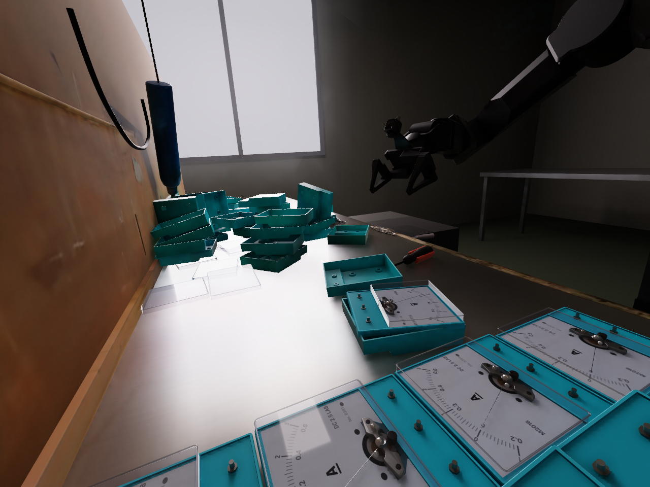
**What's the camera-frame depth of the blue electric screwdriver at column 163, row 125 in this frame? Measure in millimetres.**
648 millimetres

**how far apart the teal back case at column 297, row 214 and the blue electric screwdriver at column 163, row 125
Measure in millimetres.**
368 millimetres

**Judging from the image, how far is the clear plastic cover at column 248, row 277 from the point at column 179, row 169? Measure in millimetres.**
426 millimetres

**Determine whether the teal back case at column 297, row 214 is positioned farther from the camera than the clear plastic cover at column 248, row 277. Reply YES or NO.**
YES

